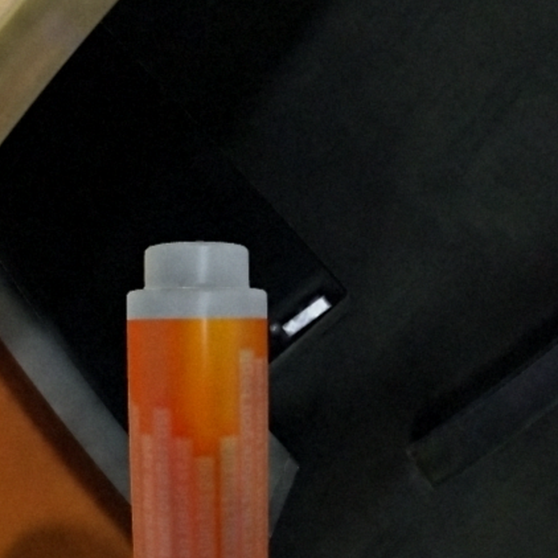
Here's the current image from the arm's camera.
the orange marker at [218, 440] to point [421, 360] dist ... 864 mm
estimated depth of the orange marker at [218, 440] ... 59 mm
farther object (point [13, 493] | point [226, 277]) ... point [13, 493]
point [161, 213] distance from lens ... 482 mm
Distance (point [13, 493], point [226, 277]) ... 363 mm
